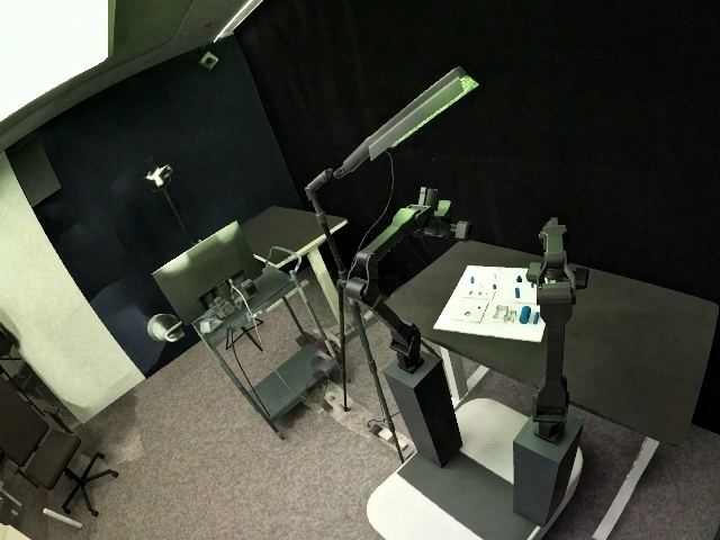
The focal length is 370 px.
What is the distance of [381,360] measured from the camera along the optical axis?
247.4cm

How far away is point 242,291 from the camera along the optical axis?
203.6 centimetres

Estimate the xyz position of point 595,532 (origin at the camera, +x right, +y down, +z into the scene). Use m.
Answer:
(0.976, 1.088, 1.061)

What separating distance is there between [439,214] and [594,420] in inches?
54.94

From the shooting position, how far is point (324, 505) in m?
1.667

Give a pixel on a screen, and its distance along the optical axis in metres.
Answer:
(204, 268), 1.802 metres

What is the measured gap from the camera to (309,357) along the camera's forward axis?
2434 millimetres

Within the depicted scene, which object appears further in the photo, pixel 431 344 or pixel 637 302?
pixel 431 344

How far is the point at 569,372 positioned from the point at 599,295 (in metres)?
0.368

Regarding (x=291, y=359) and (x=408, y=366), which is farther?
(x=291, y=359)

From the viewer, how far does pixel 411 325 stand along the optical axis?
1099 mm

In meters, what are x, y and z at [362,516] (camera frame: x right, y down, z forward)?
(0.014, 1.208, 1.557)

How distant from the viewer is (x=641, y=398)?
2.475 feet

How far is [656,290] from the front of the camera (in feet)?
3.343

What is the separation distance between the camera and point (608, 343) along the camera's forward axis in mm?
949

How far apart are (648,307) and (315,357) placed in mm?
1957

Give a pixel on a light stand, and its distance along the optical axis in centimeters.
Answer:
[378, 142], 104.7 centimeters

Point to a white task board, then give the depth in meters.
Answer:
[468,305], 1.312 meters

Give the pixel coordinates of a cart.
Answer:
(284, 394)

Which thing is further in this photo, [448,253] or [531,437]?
[448,253]

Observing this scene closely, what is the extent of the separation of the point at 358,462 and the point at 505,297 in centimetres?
122.2
